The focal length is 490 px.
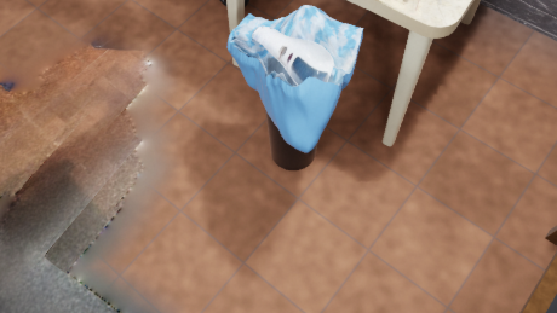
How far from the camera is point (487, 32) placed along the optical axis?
6.846ft

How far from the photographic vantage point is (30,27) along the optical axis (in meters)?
2.16

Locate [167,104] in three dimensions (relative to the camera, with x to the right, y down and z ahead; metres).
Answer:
(-0.444, -0.208, 1.955)

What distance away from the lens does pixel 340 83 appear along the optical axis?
1174 millimetres

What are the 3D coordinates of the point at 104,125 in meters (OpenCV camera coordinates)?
(-0.687, -0.124, 1.917)

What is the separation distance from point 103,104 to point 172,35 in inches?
16.86

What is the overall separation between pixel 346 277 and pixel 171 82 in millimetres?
1036

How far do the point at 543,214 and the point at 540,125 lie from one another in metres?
0.36

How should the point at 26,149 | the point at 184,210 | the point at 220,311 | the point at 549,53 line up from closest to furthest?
the point at 220,311
the point at 184,210
the point at 26,149
the point at 549,53

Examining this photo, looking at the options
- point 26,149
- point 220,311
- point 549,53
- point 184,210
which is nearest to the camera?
point 220,311

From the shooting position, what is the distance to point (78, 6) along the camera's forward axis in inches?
86.81

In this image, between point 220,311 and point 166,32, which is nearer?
point 220,311

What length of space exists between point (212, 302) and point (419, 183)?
32.94 inches

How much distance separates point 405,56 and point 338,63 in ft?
0.88

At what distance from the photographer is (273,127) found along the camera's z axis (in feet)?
5.17

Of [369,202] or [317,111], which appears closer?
[317,111]

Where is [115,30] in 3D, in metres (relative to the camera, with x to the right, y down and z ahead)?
(-0.714, -0.551, 2.135)

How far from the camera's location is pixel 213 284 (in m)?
1.63

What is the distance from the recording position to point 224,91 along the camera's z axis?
1.98 m

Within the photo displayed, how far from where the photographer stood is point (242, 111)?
76.08 inches

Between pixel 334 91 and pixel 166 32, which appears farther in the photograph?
pixel 166 32

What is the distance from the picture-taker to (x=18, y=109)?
6.425 feet

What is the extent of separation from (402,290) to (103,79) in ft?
4.66
